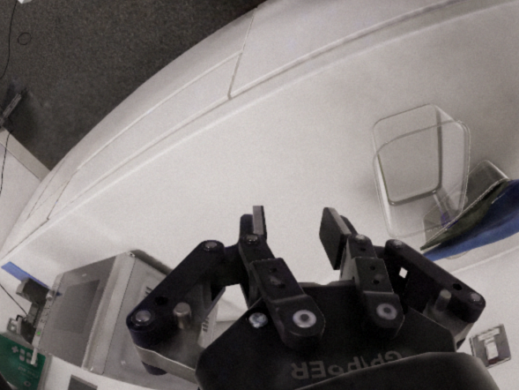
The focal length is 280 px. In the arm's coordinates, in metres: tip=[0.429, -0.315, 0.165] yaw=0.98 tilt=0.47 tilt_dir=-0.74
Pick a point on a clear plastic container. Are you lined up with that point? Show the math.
Clear plastic container: at (431, 147)
Going straight down, the gripper lands at: (286, 105)
Error right in the picture: about 0.183 m
Error up in the picture: about -0.028 m
Picture right, in the arm's axes = (cos(yaw), sin(yaw)) = (cos(0.98), sin(0.98)) = (0.557, 0.830)
Picture up, in the arm's axes = (-sin(yaw), cos(yaw)) = (-0.830, 0.557)
Move = error right * picture right + error up * picture up = 0.183 * (0.557, 0.830) + (-0.028) * (-0.830, 0.557) = (0.125, 0.136) m
Target = tip + move = (0.429, -0.315) + (0.125, 0.136) = (0.554, -0.179) m
Distance to move = sqrt(0.125^2 + 0.136^2) = 0.185 m
Lined up (within 0.02 m)? 0.185 >= 0.02, so no
